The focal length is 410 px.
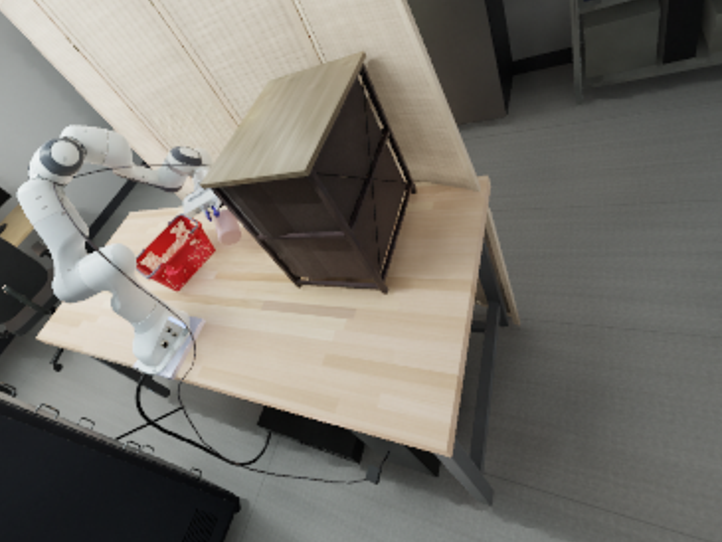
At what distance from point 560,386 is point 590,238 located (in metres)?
0.675

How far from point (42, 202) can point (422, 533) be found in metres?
1.558

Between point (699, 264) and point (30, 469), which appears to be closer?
point (30, 469)

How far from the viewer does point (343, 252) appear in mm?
1038

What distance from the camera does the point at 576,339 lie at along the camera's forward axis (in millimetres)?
1689

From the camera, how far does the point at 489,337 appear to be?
157.8cm

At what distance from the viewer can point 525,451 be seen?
154.0 cm

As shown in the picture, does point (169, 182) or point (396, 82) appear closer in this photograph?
point (396, 82)

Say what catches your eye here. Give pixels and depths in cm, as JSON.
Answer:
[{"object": "red basket", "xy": [159, 248], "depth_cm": 150.0}, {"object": "brown drawer chest", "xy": [327, 224], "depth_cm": 94.6}]

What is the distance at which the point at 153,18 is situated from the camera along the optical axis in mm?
1070

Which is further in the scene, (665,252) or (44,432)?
(665,252)

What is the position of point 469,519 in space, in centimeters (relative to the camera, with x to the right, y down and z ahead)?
(32.0, 78.7, 148.4)

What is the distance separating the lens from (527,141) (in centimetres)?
236.3

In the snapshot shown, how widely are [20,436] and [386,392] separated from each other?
3.061 feet

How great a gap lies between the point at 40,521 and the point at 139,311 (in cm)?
58.2

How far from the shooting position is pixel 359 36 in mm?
954

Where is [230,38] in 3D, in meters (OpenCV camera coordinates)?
(-0.396, -0.692, 1.089)

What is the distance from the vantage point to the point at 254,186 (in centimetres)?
88.2
